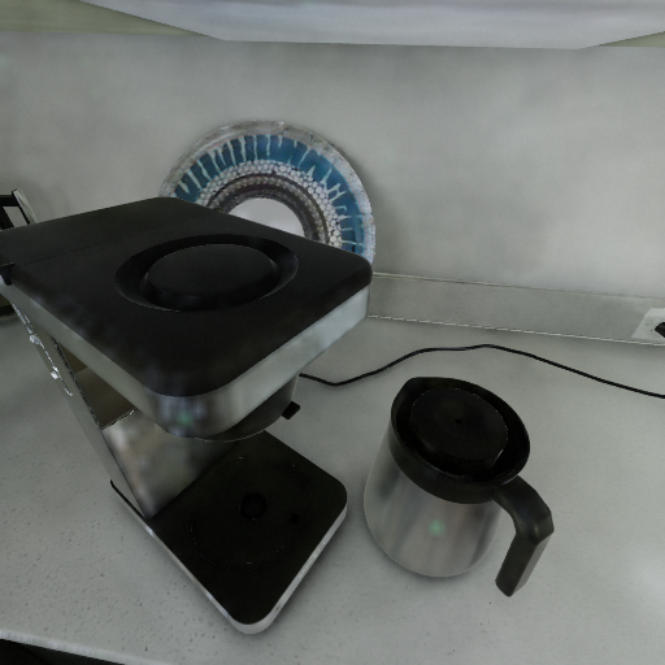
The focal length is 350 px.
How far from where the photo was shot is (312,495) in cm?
42.6

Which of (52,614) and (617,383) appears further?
(617,383)

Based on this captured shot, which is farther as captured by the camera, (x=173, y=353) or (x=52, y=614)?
(x=52, y=614)

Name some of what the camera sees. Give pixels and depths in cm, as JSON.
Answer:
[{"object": "steel jug", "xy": [420, 498], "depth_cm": 33.5}]

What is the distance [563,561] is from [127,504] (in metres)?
0.509

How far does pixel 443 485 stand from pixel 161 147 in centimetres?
75.7

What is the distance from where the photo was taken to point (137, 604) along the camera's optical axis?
0.367m

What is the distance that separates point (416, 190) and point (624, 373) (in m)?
0.534

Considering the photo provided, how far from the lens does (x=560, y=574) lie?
40.0cm

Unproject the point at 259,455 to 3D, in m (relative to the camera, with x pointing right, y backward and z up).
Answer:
(-0.097, -0.471, -0.163)

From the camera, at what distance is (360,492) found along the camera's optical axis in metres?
0.472

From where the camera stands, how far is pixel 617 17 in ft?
0.982

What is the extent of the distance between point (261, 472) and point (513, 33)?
1.954 ft

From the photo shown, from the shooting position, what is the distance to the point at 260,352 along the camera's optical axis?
17.3 centimetres

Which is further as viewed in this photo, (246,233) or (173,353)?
(246,233)

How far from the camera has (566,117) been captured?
0.576 meters

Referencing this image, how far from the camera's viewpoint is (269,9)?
31.9cm

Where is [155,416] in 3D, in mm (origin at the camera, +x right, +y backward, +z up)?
(-86, -172, -41)
